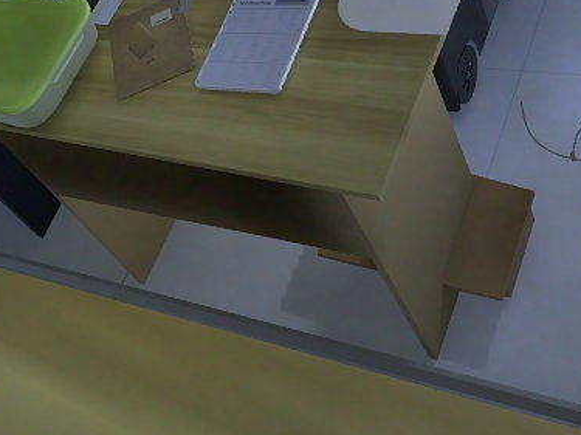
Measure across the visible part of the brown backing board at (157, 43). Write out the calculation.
Physical size ≈ 15.8 cm
Opposite edges: (113, 62), (188, 30)
Size in pixels = √((188 − 113)² + (62 − 30)²) = 82 px
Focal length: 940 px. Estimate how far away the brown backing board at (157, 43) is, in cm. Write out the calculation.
Depth = focal length × physical size ÷ size in pixels = 940 × 15.8 ÷ 82 = 181.1 cm
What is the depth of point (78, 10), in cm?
181.7
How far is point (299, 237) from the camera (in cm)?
170.7
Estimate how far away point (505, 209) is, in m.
1.941
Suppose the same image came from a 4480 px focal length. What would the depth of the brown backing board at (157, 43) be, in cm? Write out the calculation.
Depth = focal length × physical size ÷ size in pixels = 4480 × 15.8 ÷ 82 = 863.2 cm
